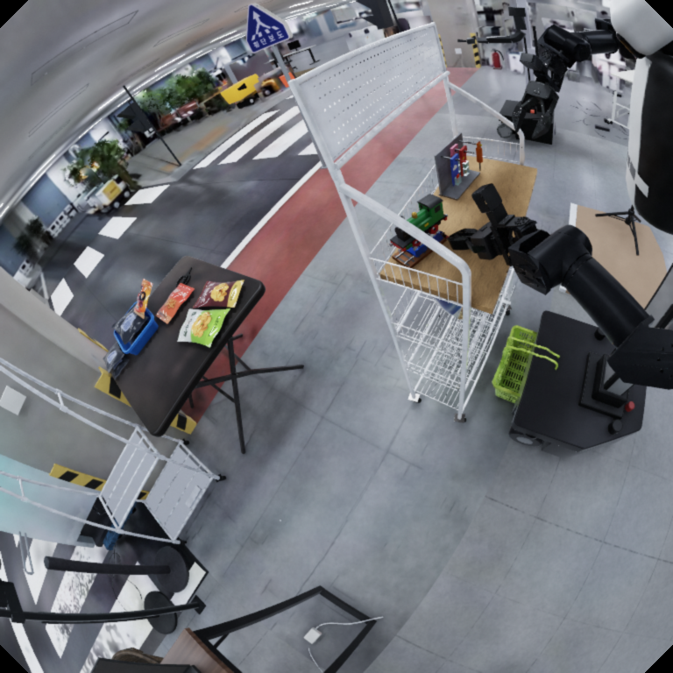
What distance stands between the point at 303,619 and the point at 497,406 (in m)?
1.435

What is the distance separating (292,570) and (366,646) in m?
0.541

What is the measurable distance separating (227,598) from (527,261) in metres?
1.966

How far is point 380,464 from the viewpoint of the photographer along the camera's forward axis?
1421 mm

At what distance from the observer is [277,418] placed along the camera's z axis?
1.735 m

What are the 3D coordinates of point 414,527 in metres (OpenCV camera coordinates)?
(0.354, 0.865, 1.210)

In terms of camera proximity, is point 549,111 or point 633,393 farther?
point 633,393

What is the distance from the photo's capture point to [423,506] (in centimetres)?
125.0

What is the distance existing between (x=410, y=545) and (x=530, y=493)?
0.592 meters

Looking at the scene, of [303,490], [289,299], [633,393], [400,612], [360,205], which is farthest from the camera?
[360,205]

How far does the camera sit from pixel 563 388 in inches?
41.36

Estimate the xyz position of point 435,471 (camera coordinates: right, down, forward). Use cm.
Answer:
(45.8, 62.5, 132.1)

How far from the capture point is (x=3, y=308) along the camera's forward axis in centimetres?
77.8

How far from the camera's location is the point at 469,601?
0.938 m

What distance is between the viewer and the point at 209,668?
0.396 metres

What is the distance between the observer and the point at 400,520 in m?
1.250

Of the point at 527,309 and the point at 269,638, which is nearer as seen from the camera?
the point at 269,638
